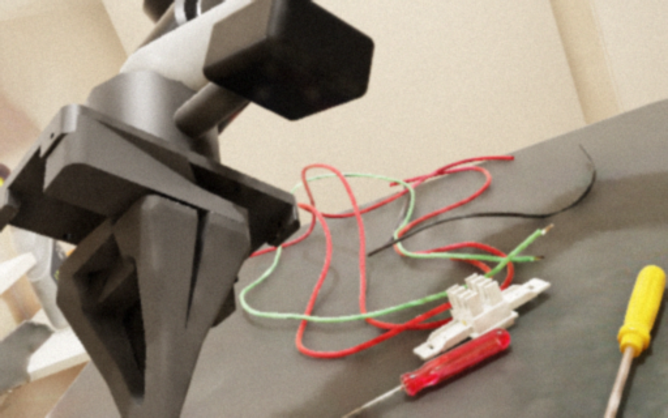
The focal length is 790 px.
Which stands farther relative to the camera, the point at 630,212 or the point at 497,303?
the point at 630,212

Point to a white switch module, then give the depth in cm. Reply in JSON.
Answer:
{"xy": [495, 312], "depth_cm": 51.5}

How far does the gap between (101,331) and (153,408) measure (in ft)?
0.145

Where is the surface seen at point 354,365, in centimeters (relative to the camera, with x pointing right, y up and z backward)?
(1.4, -11.0, -55.6)

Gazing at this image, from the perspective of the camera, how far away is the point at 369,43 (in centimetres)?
26.0

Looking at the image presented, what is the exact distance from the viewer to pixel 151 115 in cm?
30.0

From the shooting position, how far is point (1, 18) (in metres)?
1.790

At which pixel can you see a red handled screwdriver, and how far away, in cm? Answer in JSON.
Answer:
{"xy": [425, 375], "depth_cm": 48.4}

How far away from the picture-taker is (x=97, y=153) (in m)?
0.256

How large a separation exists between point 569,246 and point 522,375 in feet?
0.555

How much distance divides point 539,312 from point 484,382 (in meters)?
0.078

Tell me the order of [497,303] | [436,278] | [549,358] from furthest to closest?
[436,278] > [497,303] > [549,358]

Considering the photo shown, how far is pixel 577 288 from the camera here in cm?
53.8

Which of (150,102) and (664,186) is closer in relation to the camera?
(150,102)

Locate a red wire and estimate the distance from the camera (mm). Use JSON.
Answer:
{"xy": [410, 324], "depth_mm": 549}

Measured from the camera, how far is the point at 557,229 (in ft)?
2.101

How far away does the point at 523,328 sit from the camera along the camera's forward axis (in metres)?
0.515

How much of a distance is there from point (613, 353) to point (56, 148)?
0.333 metres

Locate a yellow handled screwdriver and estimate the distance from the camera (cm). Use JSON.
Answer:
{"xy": [645, 299], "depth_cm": 46.0}

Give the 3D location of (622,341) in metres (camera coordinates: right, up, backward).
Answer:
(0.159, -0.073, -0.435)

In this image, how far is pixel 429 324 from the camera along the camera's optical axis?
55.7cm
